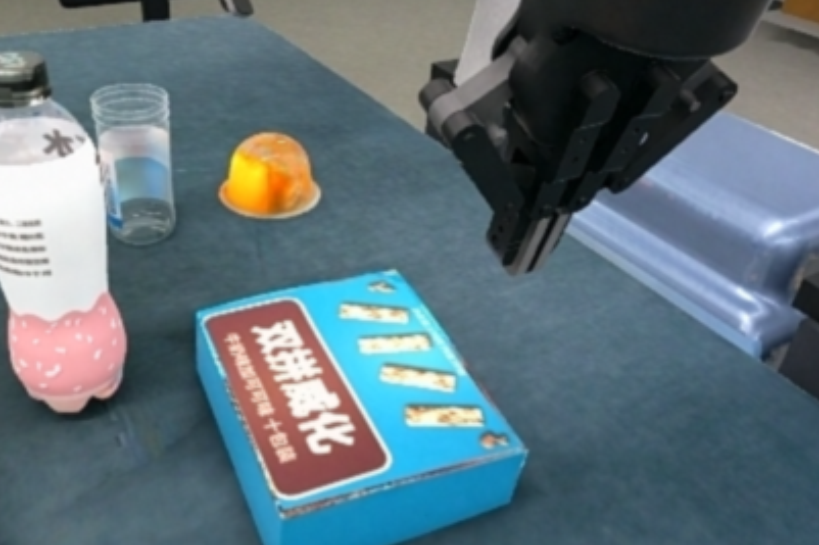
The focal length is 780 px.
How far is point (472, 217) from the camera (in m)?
0.70
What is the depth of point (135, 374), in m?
0.50
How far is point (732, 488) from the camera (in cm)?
45.6
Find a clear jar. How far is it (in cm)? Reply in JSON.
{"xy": [129, 133], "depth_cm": 56.8}
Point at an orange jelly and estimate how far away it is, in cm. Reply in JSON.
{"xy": [268, 166], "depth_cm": 66.2}
